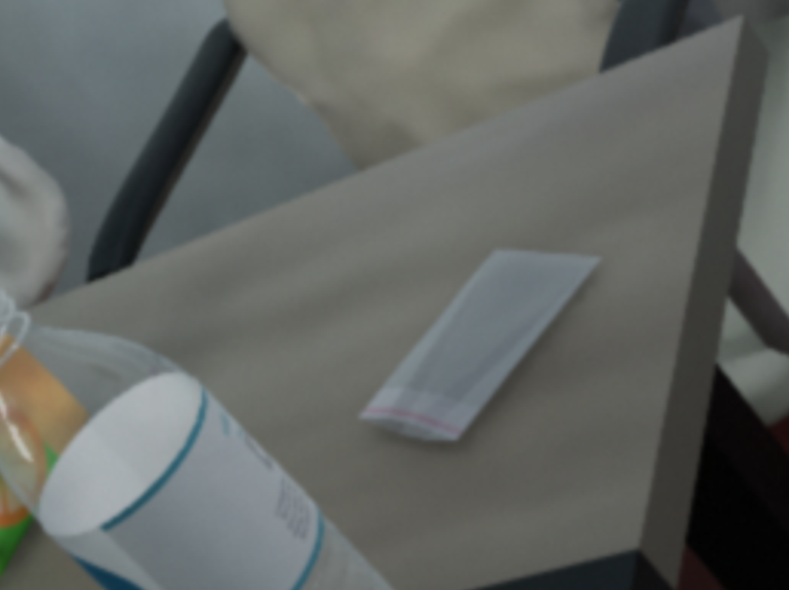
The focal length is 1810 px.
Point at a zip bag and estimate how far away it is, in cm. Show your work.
Pixel: (466, 337)
Edges: (403, 433), (547, 254)
Size in pixels = sqrt((547 - 403)^2 + (433 - 254)^2) = 230 px
Physical size: about 9.9 cm
Depth = focal length * physical size / size in pixels = 1810 * 9.9 / 230 = 77.9 cm
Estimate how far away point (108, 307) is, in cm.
104.3
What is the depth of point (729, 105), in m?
0.768
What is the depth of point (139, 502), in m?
0.500
